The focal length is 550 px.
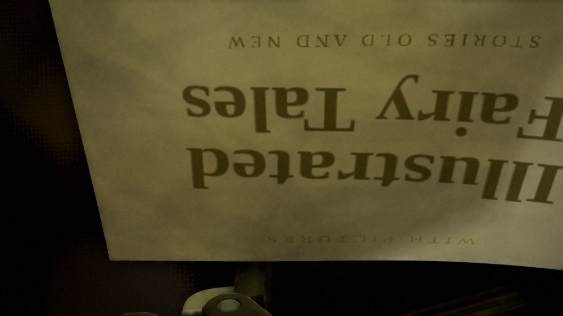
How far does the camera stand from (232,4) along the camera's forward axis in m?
0.102

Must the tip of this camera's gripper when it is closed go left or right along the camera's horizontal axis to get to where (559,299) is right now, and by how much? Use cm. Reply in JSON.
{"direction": "right", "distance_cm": 3.6}

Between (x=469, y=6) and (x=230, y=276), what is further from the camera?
(x=230, y=276)

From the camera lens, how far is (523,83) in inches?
4.29

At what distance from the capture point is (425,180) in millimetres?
123

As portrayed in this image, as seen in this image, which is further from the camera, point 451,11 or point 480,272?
point 480,272

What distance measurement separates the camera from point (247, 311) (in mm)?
114

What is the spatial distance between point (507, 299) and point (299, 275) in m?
0.067

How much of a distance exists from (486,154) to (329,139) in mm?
34

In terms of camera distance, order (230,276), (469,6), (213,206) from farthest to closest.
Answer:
(230,276), (213,206), (469,6)

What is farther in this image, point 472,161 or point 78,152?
point 78,152

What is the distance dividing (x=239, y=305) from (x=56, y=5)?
0.227 ft

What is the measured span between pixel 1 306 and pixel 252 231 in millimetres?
94

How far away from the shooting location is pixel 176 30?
0.344 ft

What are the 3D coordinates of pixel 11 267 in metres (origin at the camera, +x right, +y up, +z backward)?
(-0.080, -0.032, -0.163)

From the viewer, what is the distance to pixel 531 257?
13.3 centimetres

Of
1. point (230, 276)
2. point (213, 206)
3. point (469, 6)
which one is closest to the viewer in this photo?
point (469, 6)

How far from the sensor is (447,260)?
0.136 metres

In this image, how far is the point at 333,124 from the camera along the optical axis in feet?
0.380

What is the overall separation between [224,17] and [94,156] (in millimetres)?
43

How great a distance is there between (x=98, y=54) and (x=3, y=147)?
5.3cm

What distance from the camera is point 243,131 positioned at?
0.383 ft

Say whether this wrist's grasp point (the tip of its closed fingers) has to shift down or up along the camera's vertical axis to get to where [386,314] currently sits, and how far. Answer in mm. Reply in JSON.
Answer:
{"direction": "down", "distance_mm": 23}

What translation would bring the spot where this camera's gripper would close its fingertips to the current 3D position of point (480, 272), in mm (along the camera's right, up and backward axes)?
(29, -7, 0)

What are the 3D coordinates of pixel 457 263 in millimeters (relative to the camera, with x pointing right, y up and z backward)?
(54, -32, -169)

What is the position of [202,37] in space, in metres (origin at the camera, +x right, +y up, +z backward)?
(-0.015, 0.023, -0.105)

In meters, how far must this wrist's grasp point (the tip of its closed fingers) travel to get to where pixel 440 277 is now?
0.019
